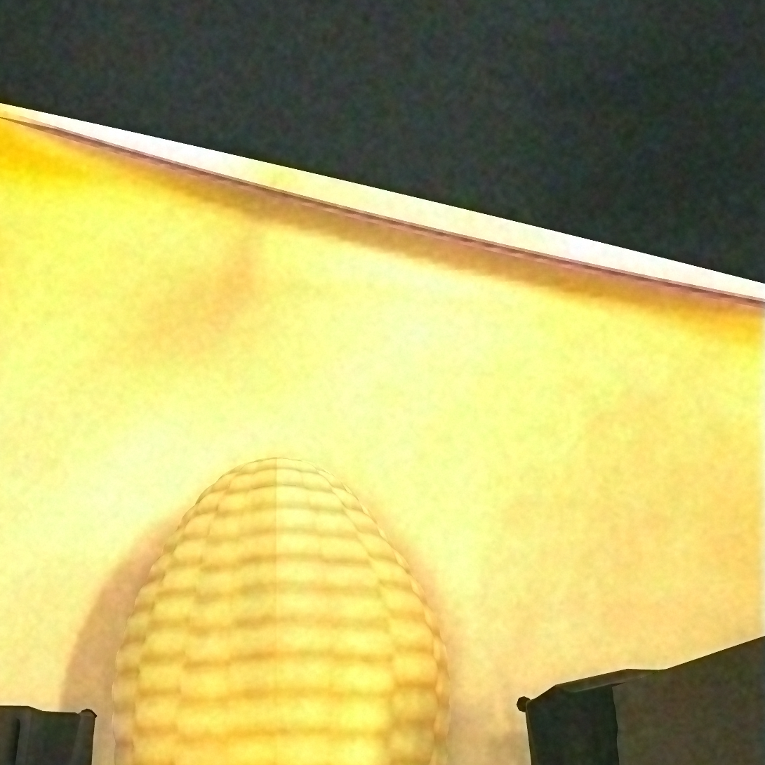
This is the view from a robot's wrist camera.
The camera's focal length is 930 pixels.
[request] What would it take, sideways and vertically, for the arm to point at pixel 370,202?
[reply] Getting the TCP in line with pixel 370,202 takes 0.010 metres to the right and 0.083 metres up.
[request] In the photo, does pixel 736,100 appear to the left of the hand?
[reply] no
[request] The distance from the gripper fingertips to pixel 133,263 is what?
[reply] Distance from the fingertips to pixel 133,263: 0.090 metres.
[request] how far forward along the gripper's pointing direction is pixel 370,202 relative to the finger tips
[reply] For the fingertips to be even with pixel 370,202, the arm must advance 0.035 metres.
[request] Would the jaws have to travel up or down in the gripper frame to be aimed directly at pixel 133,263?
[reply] In the tool frame, the vertical direction toward pixel 133,263 is up.
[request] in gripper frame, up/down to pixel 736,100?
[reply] From the hand camera's perspective, pixel 736,100 is offset from the gripper centerline by 0.113 metres up.
